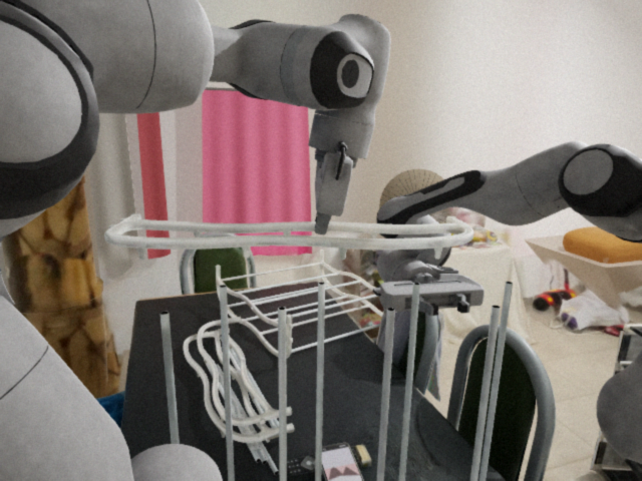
Please report the distance between the lens and the spot at (226, 257).
(1) 108.6 cm (2) 188.5 cm
(2)
does the metal pole at (225, 334) exceed 30 cm in distance from the camera
(1) Yes (2) No
(1)
quick check: the white pole at (281, 418) or the spot at (167, 227) closer to cam?
(1) the white pole at (281, 418) (2) the spot at (167, 227)
(1)
Is the spot at (205, 84) out past 90 cm from the camera?
(1) No (2) Yes
(1)
Give an estimate of the distance between the spot at (500, 458) and the white pole at (281, 418).
(1) 143.5 cm (2) 68.7 cm
(2)
